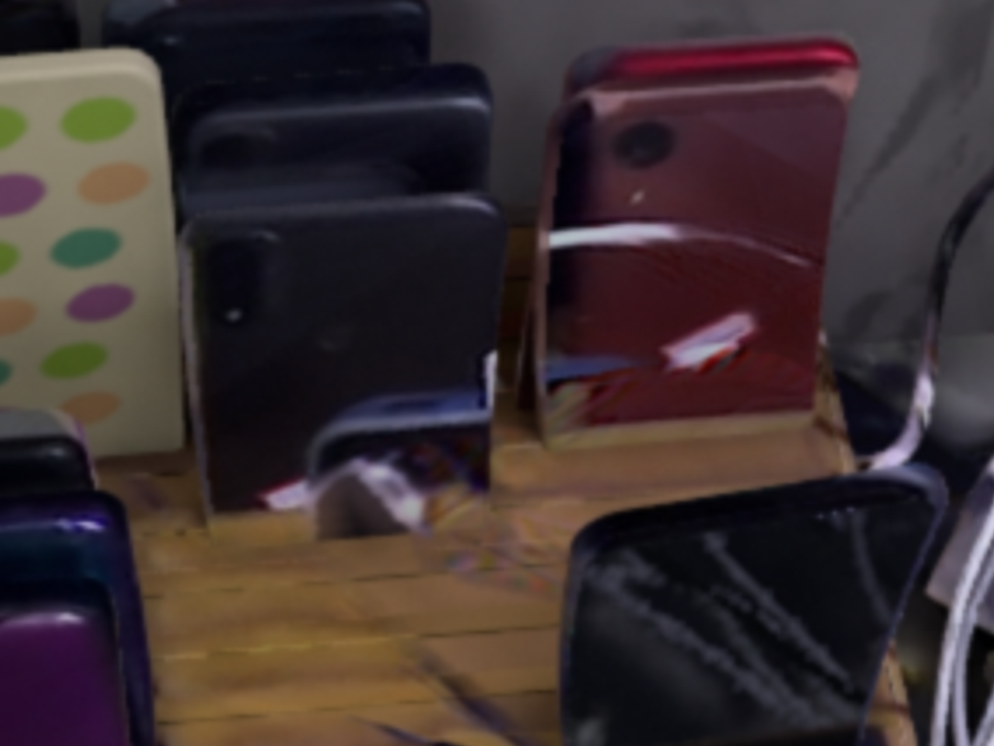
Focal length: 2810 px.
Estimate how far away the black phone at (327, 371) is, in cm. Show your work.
Real size ≈ 7.6 cm
Edges: (189, 382), (496, 358)
Apparent size = √((496 - 189)² + (382 - 358)²) = 308 px
Distance from the camera = focal length × real size / apparent size = 2810 × 7.6 / 308 = 69.3 cm
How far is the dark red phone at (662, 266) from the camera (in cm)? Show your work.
Real size ≈ 7.6 cm
Edges: (535, 266), (826, 266)
Apparent size = 826 - 535 = 291 px
Distance from the camera = focal length × real size / apparent size = 2810 × 7.6 / 291 = 73.4 cm
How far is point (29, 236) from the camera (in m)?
0.691
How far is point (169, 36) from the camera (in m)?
0.699
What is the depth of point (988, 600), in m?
0.770
